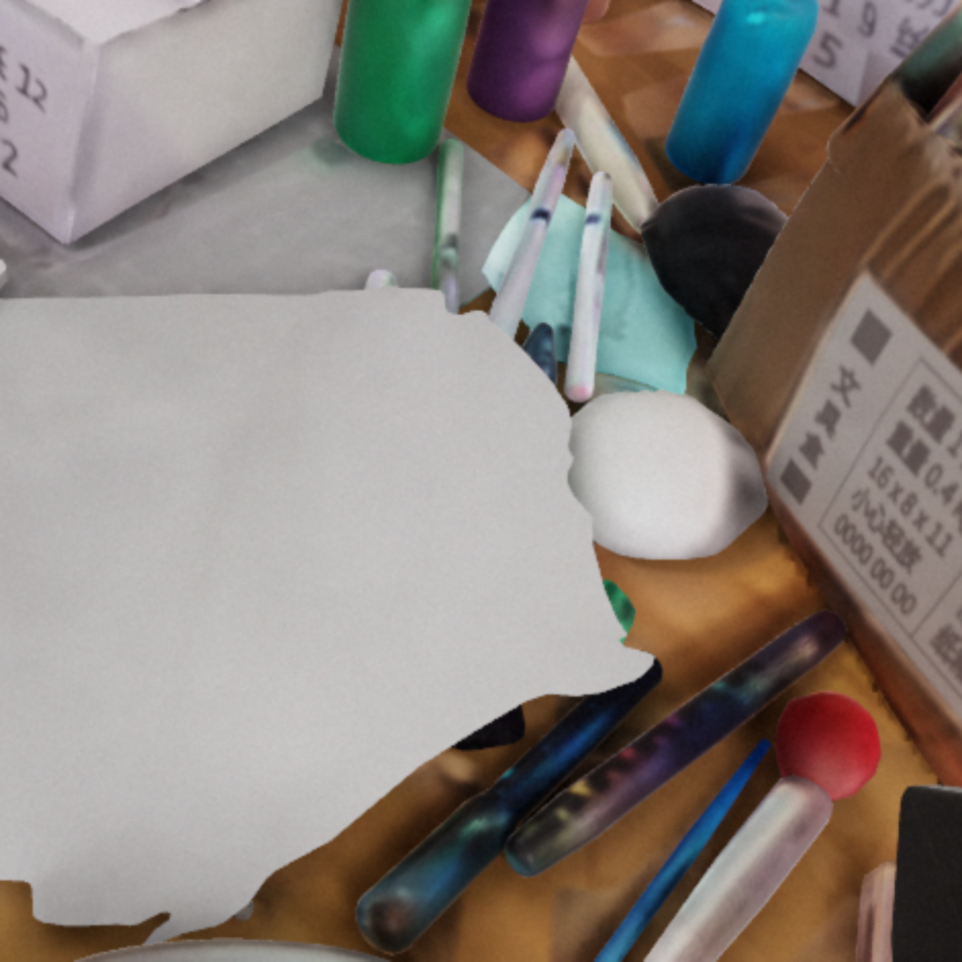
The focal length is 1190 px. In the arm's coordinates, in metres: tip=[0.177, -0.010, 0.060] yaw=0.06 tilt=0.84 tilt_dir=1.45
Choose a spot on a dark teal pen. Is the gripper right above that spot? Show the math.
Dark teal pen: at (532, 779)
Going straight down, the gripper lands: below the image
Gap right in the image: about 0.058 m
Gap up in the image: about 0.073 m
Image right, in the arm's axes = (cos(yaw), sin(yaw)) = (cos(0.06), sin(0.06)) = (0.998, 0.060)
Image up, in the arm's axes = (-sin(yaw), cos(yaw)) = (-0.060, 0.998)
Move = gap right * image right + gap up * image up = 0.058 * (0.998, 0.060) + 0.073 * (-0.060, 0.998) = (0.054, 0.076) m
Target = tip + move = (0.177, -0.010) + (0.054, 0.076) = (0.231, 0.066) m
Length of the move = sqrt(0.054^2 + 0.076^2) = 0.093 m
Lined up (within 0.02 m)? 0.093 >= 0.02, so no
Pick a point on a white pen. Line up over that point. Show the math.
White pen: at (583, 327)
Going straight down, the gripper lands: below the image
Gap right in the image: about 0.080 m
Gap up in the image: about 0.211 m
Image right, in the arm's axes = (cos(yaw), sin(yaw)) = (cos(0.06), sin(0.06)) = (0.998, 0.060)
Image up, in the arm's axes = (-sin(yaw), cos(yaw)) = (-0.060, 0.998)
Move = gap right * image right + gap up * image up = 0.080 * (0.998, 0.060) + 0.211 * (-0.060, 0.998) = (0.067, 0.215) m
Target = tip + move = (0.177, -0.010) + (0.067, 0.215) = (0.244, 0.205) m
Length of the move = sqrt(0.067^2 + 0.215^2) = 0.225 m
Already lined up (within 0.02 m)? 0.225 >= 0.02, so no
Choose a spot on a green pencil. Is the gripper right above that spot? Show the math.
Green pencil: at (446, 193)
Going straight down, the gripper lands: below the image
Gap right in the image: about 0.039 m
Gap up in the image: about 0.261 m
Image right, in the arm's axes = (cos(yaw), sin(yaw)) = (cos(0.06), sin(0.06)) = (0.998, 0.060)
Image up, in the arm's axes = (-sin(yaw), cos(yaw)) = (-0.060, 0.998)
Move = gap right * image right + gap up * image up = 0.039 * (0.998, 0.060) + 0.261 * (-0.060, 0.998) = (0.023, 0.263) m
Target = tip + move = (0.177, -0.010) + (0.023, 0.263) = (0.200, 0.253) m
Length of the move = sqrt(0.023^2 + 0.263^2) = 0.264 m
Lined up (within 0.02 m)? 0.264 >= 0.02, so no
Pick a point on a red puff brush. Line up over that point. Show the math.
Red puff brush: at (744, 881)
Going straight down, the gripper lands: below the image
Gap right in the image: about 0.100 m
Gap up in the image: about 0.050 m
Image right, in the arm's axes = (cos(yaw), sin(yaw)) = (cos(0.06), sin(0.06)) = (0.998, 0.060)
Image up, in the arm's axes = (-sin(yaw), cos(yaw)) = (-0.060, 0.998)
Move = gap right * image right + gap up * image up = 0.100 * (0.998, 0.060) + 0.050 * (-0.060, 0.998) = (0.097, 0.056) m
Target = tip + move = (0.177, -0.010) + (0.097, 0.056) = (0.274, 0.046) m
Length of the move = sqrt(0.097^2 + 0.056^2) = 0.112 m
Already lined up (within 0.02 m)? 0.112 >= 0.02, so no
